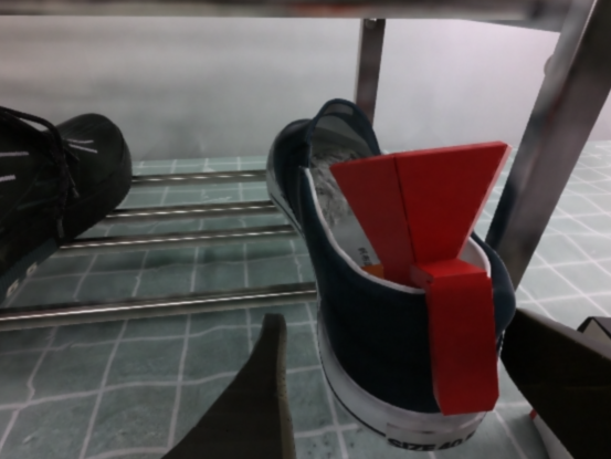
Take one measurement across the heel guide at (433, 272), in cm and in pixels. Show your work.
Actual size: about 7.0 cm
Opposite edges: (420, 150), (450, 415)
Size in pixels = sqrt((450 - 420)^2 + (415 - 150)^2) = 267 px
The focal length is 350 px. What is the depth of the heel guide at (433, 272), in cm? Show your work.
Depth = focal length * actual size / size in pixels = 350 * 7.0 / 267 = 9.2 cm
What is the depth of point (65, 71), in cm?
45.1
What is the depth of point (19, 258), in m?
0.19
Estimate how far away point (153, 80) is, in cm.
47.1
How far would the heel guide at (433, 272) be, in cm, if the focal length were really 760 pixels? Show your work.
Depth = focal length * actual size / size in pixels = 760 * 7.0 / 267 = 19.9 cm
